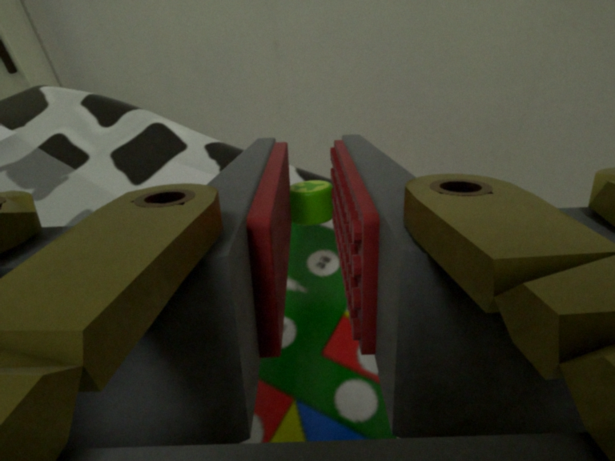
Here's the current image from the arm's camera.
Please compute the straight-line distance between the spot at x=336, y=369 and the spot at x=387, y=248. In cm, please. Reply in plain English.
From the spot at x=336, y=369 to the spot at x=387, y=248 it is 7 centimeters.

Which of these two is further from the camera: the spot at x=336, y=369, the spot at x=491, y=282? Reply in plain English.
Measured from the camera, the farther of the spot at x=336, y=369 and the spot at x=491, y=282 is the spot at x=336, y=369.

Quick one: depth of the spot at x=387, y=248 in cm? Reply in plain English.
The z-distance from the camera to the spot at x=387, y=248 is 5 centimeters.

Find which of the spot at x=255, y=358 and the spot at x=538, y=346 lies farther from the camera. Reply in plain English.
Of the spot at x=255, y=358 and the spot at x=538, y=346, the one sitting further away is the spot at x=255, y=358.

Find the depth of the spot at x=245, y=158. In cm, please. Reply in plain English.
The range from the camera to the spot at x=245, y=158 is 8 centimeters.

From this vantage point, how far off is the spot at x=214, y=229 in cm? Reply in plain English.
The spot at x=214, y=229 lies at roughly 4 centimeters from the camera.

